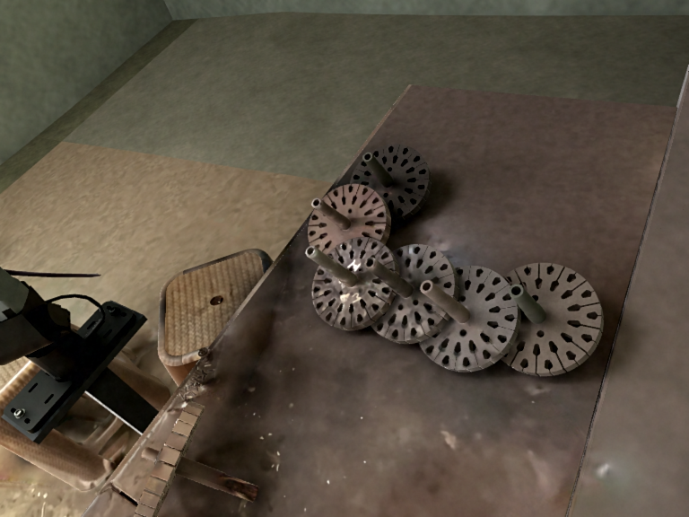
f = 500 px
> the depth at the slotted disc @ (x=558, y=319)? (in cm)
54.7 centimetres.
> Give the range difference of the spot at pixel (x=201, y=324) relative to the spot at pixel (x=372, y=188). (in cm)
28.2 centimetres.
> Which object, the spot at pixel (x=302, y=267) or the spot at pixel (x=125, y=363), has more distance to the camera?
The spot at pixel (x=125, y=363).
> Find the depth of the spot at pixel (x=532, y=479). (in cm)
49.2 centimetres.
